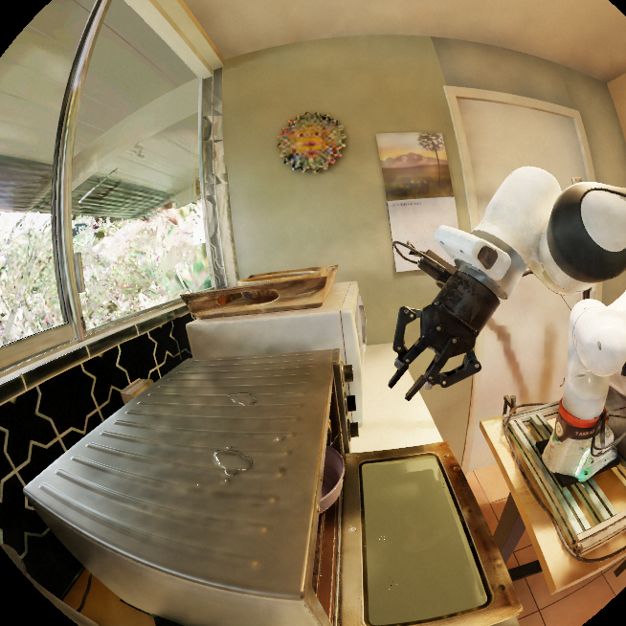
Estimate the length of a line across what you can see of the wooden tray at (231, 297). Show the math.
Actual size ≈ 37.0 cm
Opposite edges: (183, 300), (333, 285)
Apparent size = √((333 - 183)² + (300 - 285)²) = 151 px
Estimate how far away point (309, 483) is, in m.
0.183
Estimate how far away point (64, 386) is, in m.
0.303
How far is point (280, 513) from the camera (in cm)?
15.4
